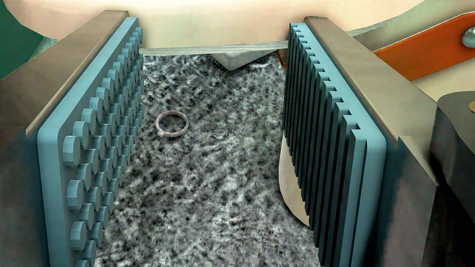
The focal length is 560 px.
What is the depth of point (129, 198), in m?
0.303
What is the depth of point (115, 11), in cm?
10.9
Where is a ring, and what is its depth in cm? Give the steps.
Location: (173, 134)
Edges: (155, 125), (188, 122)
Size in the image = √((188 − 155)² + (125 − 122)²) = 33 px
Physical size ≈ 2.0 cm
Distance from the camera = focal length × physical size ÷ size in the image = 560 × 2.0 ÷ 33 = 33.9 cm
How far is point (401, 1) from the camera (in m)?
0.116
